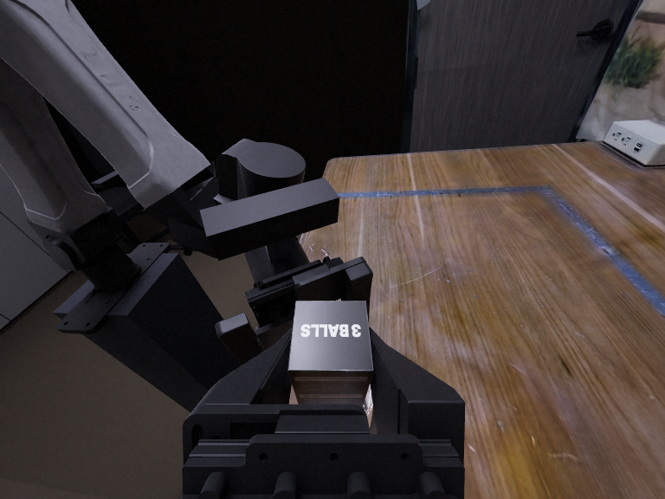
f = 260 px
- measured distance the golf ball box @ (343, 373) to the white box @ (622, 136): 82 cm
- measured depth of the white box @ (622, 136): 57 cm
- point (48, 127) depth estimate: 28 cm
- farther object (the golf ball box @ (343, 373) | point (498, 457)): Point (498, 457)
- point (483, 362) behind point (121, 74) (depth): 6 cm
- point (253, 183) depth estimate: 21 cm
